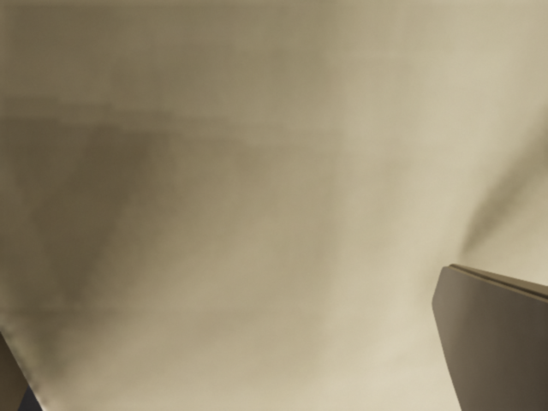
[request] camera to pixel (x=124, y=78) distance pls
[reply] Estimated at 6.1 cm.
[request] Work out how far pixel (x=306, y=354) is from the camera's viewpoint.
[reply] Roughly 10.9 cm.
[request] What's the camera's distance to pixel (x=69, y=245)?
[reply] About 7.0 cm from the camera.
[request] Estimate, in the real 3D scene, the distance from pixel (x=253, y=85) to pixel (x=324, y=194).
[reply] roughly 2.4 cm
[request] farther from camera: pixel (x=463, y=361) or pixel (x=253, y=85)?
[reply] I'd go with pixel (x=463, y=361).
